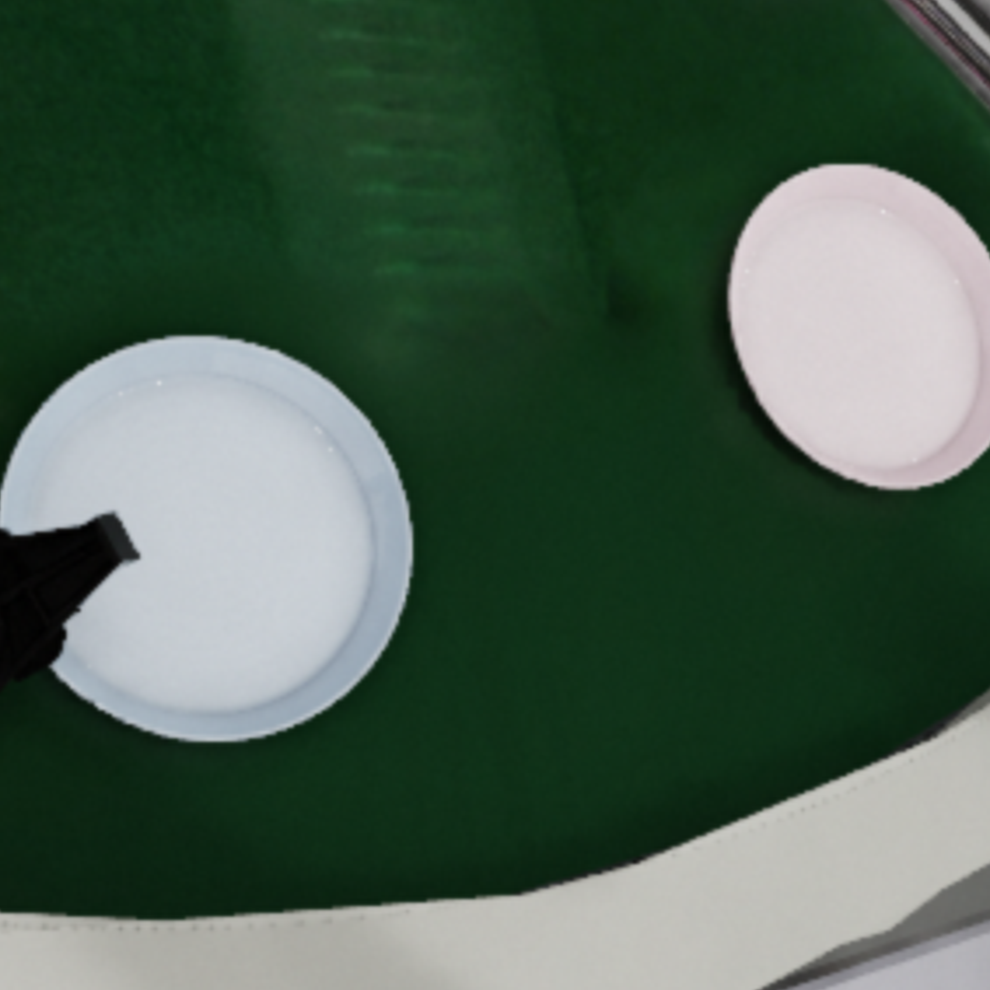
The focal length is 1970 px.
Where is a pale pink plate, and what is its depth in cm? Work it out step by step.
Location: (879, 292)
Opposite edges: (755, 208), (989, 442)
Size in pixels = √((989 − 755)² + (442 − 208)²) = 331 px
Real size ≈ 17.9 cm
Distance = focal length × real size / size in pixels = 1970 × 17.9 / 331 = 106.5 cm
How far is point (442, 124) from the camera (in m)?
0.977
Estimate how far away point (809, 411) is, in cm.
103.4
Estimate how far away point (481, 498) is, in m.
0.941
